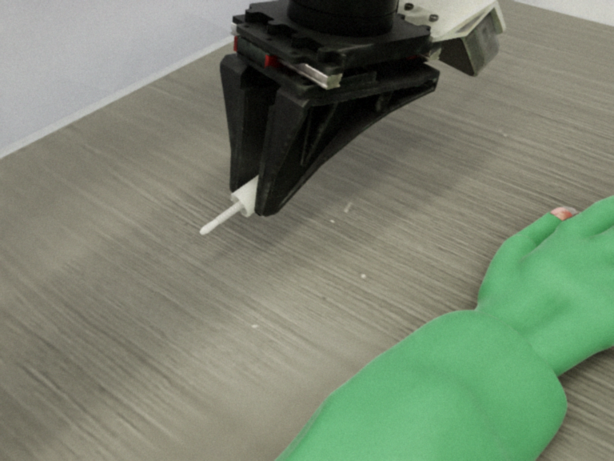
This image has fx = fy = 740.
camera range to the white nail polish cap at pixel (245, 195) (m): 0.410
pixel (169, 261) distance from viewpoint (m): 0.461
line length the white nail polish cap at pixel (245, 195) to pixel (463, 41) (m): 0.152
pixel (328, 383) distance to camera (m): 0.382
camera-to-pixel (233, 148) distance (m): 0.414
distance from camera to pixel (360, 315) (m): 0.418
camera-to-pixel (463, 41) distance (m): 0.421
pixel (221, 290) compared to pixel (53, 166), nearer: pixel (221, 290)
